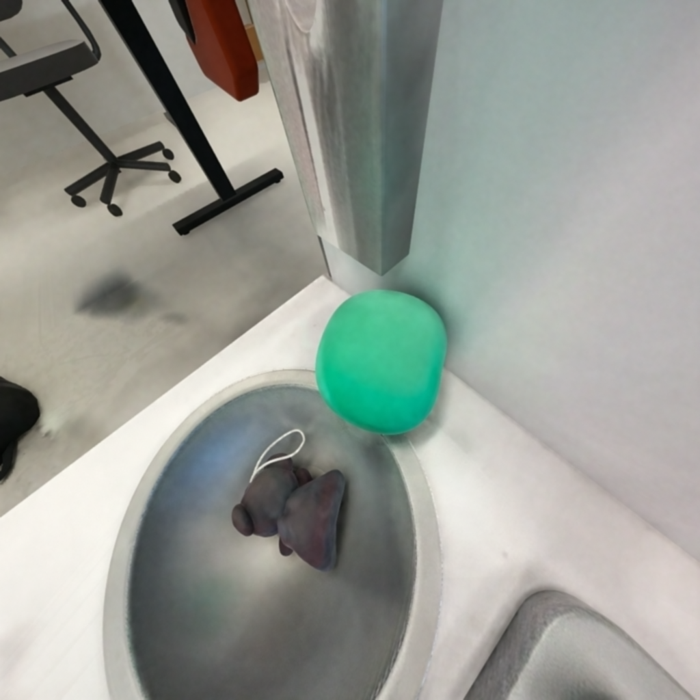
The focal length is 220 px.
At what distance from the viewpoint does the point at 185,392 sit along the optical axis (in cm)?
14.9

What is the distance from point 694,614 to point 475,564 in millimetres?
74

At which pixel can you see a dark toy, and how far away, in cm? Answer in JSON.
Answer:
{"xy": [312, 518], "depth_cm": 11.9}

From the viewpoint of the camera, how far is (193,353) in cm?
71.8

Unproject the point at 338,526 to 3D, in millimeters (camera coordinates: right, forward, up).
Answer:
(-8, 146, -118)

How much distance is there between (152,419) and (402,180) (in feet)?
0.623

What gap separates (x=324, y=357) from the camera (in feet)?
0.295

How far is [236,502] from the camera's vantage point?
15.2cm

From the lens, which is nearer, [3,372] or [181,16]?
[181,16]

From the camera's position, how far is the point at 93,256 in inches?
41.34

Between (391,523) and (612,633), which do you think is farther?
(391,523)

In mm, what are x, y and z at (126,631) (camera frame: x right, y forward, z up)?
(-99, 97, -124)

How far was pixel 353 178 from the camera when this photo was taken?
0.065m

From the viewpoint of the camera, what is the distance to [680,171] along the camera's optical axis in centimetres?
3.5

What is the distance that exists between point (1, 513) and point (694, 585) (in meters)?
1.188

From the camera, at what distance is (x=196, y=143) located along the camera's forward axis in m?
0.863

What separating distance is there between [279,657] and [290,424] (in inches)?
4.36

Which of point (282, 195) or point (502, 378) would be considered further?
point (282, 195)

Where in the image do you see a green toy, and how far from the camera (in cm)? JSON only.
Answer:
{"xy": [359, 364], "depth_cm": 8.0}
